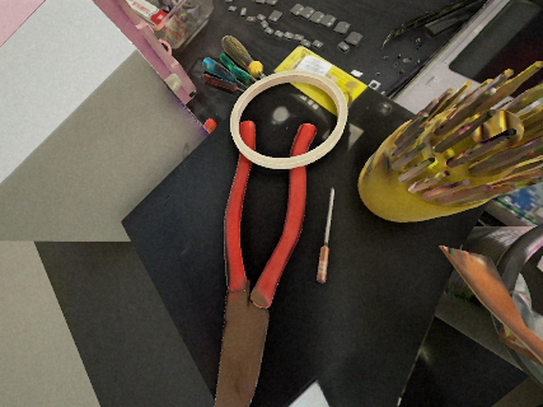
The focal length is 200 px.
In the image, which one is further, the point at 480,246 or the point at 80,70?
the point at 480,246

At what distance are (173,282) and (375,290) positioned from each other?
0.469 feet

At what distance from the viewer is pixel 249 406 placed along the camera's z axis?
12.5cm

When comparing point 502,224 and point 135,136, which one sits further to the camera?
point 502,224

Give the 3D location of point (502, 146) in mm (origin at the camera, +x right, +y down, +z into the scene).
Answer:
(72, -18, 69)

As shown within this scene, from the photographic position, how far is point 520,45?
205 millimetres

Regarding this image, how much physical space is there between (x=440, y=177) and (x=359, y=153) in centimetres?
7.7

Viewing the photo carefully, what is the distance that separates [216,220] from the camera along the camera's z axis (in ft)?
0.497

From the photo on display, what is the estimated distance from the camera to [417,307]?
12.4 cm

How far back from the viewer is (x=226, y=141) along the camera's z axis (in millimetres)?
163

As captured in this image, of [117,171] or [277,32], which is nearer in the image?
[117,171]

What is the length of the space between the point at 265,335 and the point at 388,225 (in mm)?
107

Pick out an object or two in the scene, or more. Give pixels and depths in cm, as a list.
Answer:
- bent orange strip (528, 324): 8.8 cm
- small precision screwdriver (322, 258): 13.2 cm
- red handled pliers (235, 363): 12.5 cm

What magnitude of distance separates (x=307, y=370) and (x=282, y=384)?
18 mm

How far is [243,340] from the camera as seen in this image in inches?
4.99

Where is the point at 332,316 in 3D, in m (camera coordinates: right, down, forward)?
(0.037, 0.071, 0.129)

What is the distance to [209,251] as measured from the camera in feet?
0.484

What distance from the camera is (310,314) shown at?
131 mm
